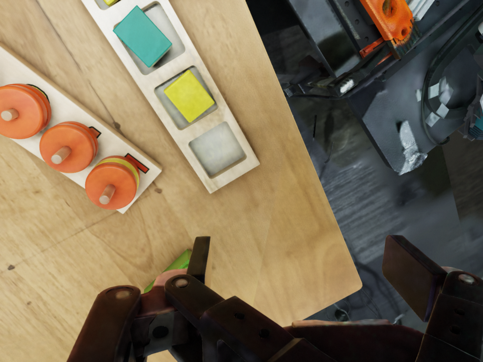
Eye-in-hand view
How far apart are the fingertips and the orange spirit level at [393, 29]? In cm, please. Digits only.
33.7

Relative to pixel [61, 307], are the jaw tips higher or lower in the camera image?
higher

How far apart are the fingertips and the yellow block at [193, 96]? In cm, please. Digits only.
14.6

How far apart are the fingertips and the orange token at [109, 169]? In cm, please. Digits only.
14.8

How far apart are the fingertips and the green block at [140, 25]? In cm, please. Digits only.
17.2

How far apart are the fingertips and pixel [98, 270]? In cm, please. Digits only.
22.5

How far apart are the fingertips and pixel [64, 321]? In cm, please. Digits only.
27.9

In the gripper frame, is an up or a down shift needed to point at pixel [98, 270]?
down

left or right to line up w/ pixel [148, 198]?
left

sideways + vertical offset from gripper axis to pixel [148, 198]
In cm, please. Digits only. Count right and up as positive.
-10.7, -1.9

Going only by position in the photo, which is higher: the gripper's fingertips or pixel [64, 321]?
the gripper's fingertips

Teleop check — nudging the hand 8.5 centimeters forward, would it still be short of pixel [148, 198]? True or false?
true

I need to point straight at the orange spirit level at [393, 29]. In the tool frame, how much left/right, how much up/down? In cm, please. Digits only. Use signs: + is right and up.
16.5, 14.6

